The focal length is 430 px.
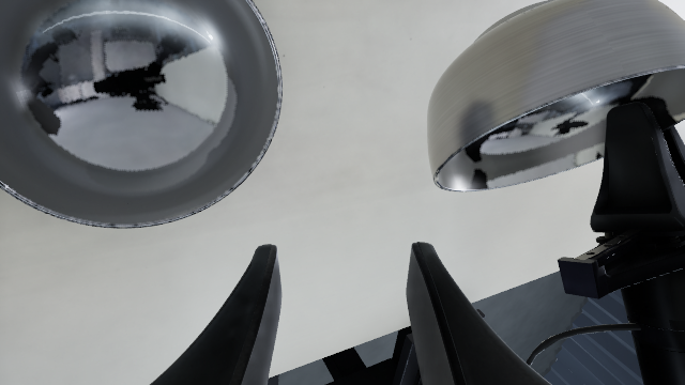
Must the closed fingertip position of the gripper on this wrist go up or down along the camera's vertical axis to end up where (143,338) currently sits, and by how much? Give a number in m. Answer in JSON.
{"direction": "down", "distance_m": 0.097}

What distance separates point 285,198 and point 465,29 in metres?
0.20

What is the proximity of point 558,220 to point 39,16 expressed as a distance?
586 millimetres

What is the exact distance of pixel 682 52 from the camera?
16.4 cm

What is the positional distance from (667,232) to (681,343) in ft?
0.22

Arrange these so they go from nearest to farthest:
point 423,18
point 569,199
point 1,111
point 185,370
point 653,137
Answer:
point 185,370
point 1,111
point 653,137
point 423,18
point 569,199

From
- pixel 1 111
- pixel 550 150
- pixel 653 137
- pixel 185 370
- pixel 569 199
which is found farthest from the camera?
pixel 569 199

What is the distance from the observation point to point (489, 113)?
0.600ft

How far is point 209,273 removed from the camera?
345 mm

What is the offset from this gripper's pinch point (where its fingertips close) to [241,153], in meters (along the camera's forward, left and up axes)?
(0.108, 0.059, 0.044)

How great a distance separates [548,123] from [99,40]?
27.5cm

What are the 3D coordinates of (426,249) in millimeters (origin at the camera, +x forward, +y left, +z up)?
(125, -25, -17)

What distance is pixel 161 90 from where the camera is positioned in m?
0.25

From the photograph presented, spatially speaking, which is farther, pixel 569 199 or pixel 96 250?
pixel 569 199

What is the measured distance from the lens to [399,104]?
0.35m

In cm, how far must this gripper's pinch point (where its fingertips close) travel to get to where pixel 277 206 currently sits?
21.3

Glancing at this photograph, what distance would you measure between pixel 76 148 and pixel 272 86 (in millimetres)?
111

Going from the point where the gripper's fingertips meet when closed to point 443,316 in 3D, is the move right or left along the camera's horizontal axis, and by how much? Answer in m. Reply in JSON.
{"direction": "right", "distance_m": 0.023}

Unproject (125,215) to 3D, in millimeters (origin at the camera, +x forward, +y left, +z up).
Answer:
(224, 114, -12)

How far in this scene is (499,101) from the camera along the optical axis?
0.592 feet

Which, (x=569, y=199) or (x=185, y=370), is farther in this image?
(x=569, y=199)

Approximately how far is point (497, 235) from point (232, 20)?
1.355 feet

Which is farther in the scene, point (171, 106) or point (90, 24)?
point (171, 106)

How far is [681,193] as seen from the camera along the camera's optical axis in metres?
0.23

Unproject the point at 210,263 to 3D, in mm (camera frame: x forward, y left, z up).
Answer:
(341, 105, -57)

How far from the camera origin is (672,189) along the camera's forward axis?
23.2cm

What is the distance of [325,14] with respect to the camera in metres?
0.28
